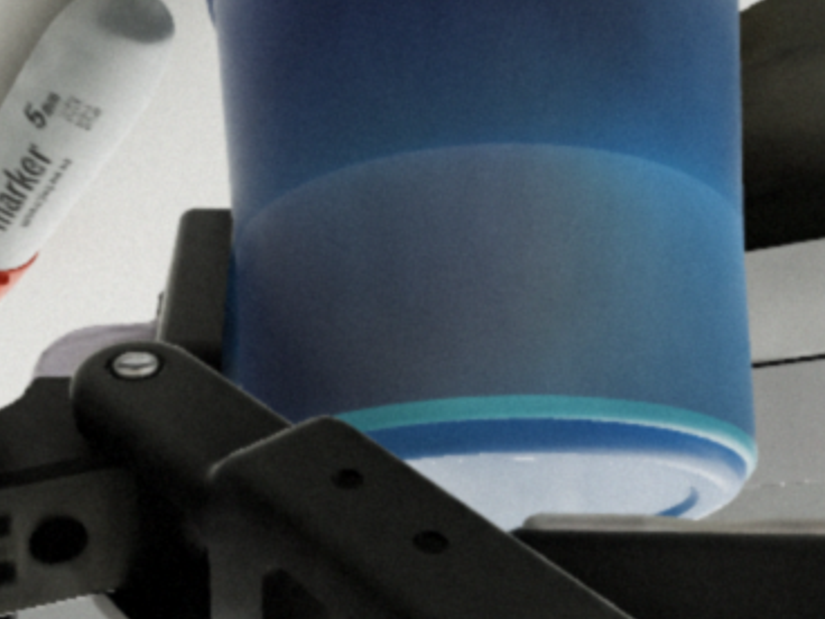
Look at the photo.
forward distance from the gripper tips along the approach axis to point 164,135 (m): 0.064
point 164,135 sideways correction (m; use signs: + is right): -0.064
